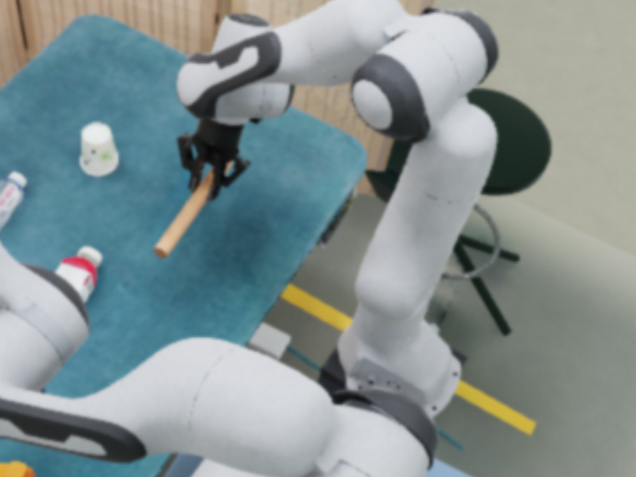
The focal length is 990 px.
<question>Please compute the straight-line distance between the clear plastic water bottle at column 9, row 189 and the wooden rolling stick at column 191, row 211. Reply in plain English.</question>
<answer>Measured point to point, the clear plastic water bottle at column 9, row 189 and the wooden rolling stick at column 191, row 211 are 35 cm apart.</answer>
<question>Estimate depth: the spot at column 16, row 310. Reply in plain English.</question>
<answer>The spot at column 16, row 310 lies at roughly 105 cm from the camera.</answer>
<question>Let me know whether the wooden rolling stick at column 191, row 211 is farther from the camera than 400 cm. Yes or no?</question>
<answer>no</answer>
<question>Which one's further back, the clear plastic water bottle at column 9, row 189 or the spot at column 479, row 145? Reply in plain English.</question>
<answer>Of the two, the clear plastic water bottle at column 9, row 189 and the spot at column 479, row 145, the farther is the clear plastic water bottle at column 9, row 189.</answer>
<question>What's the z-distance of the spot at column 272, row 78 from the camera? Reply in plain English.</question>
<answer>In camera coordinates, the spot at column 272, row 78 has a depth of 139 cm.</answer>
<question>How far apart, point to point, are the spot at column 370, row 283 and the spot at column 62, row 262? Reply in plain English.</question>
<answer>Going straight from the spot at column 370, row 283 to the spot at column 62, row 262 covers 62 cm.</answer>
